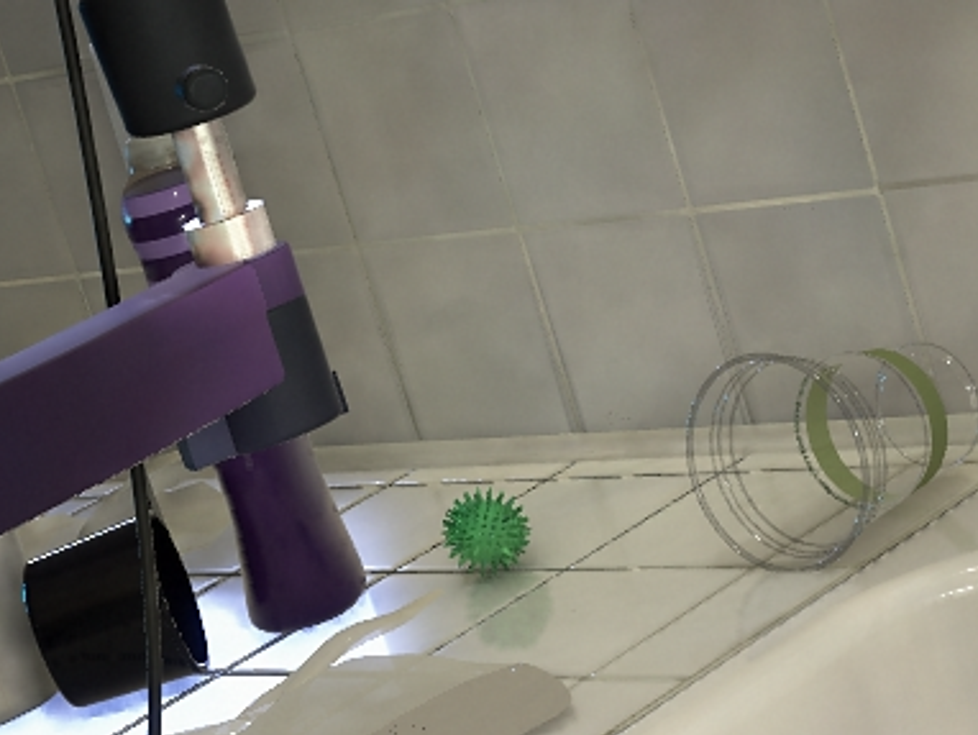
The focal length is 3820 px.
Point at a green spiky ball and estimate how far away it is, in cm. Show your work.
Location: (480, 544)
Edges: (442, 531), (524, 531)
Apparent span = 524 - 442 = 82 px
True span ≈ 3.6 cm
Distance from the camera = focal length · true span / apparent span = 3820 · 3.6 / 82 = 167.7 cm
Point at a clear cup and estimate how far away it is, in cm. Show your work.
Location: (792, 503)
Edges: (689, 470), (975, 447)
Apparent span = √((975 - 689)² + (470 - 447)²) = 287 px
True span ≈ 12.5 cm
Distance from the camera = focal length · true span / apparent span = 3820 · 12.5 / 287 = 166.4 cm
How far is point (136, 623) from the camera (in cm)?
164.7
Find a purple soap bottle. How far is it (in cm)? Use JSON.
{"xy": [288, 492], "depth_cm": 167.2}
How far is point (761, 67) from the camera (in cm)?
167.3
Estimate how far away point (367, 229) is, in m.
1.886
